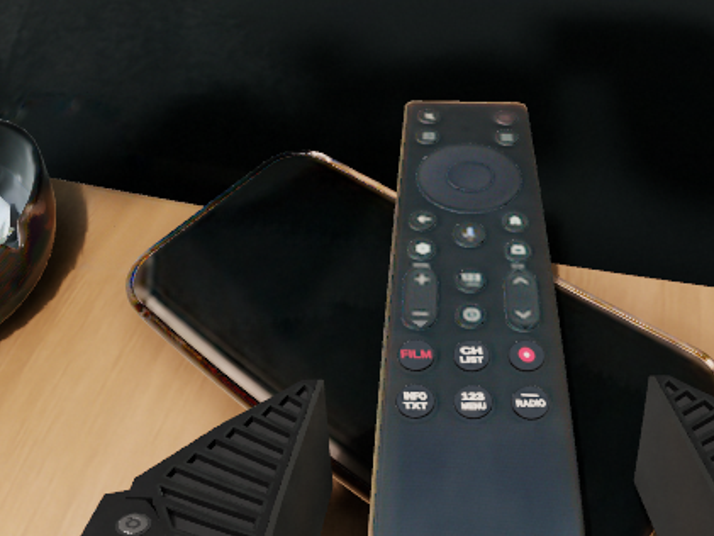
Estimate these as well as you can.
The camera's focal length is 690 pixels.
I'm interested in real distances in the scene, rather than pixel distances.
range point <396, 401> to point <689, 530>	68 millimetres
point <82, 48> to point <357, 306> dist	302 millimetres
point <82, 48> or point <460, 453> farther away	point <82, 48>
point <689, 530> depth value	104 millimetres
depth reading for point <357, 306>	191 millimetres
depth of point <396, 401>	151 millimetres
